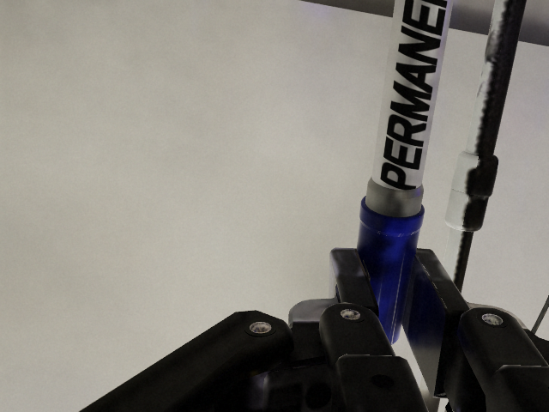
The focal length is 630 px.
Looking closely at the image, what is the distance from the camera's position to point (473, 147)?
2.016 ft

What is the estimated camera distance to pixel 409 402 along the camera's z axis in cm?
9.0

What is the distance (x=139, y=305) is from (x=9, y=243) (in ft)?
0.450

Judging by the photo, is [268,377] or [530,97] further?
[530,97]

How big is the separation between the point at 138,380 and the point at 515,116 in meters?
0.734

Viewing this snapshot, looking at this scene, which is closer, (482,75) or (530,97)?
(482,75)

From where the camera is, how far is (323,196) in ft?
2.189

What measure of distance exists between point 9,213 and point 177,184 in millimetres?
149

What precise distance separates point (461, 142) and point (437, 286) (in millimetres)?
616

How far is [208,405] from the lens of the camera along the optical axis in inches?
4.02

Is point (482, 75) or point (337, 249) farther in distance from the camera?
point (482, 75)

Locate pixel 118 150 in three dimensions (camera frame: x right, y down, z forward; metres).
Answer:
(-0.138, -0.049, 0.557)

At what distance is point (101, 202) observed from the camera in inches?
22.24

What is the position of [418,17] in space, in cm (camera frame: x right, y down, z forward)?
(3.0, -4.0, 13.3)

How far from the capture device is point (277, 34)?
58.8 cm

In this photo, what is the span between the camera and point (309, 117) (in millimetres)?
630

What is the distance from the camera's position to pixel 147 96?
55.3cm

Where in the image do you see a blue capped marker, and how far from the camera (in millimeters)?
(387, 184), 151 millimeters
